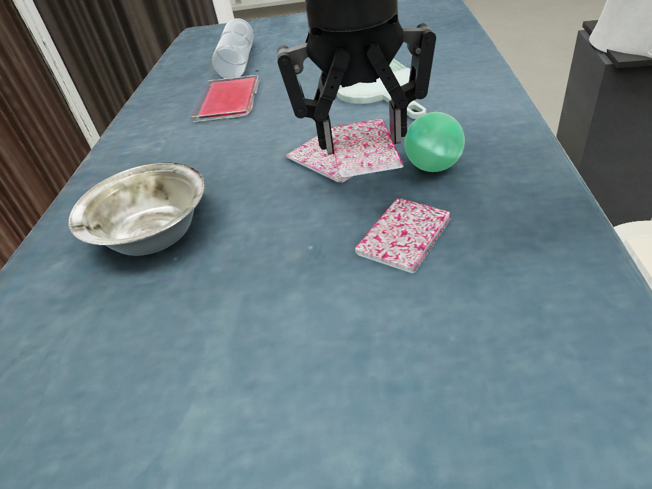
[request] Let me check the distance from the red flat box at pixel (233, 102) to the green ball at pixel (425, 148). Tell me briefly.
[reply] I'd say 0.344 metres.
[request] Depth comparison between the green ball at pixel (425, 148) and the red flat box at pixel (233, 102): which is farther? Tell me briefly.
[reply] It's the red flat box.
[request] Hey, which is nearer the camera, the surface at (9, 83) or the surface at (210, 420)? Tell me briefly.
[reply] Closer: the surface at (210, 420)
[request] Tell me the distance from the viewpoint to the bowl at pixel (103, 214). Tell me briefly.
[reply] Depth: 0.516 metres.
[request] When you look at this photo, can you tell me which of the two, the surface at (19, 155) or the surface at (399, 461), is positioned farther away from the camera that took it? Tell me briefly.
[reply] The surface at (19, 155) sits farther back.
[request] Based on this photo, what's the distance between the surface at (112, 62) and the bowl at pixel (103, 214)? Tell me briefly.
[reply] It comes to 0.872 metres.
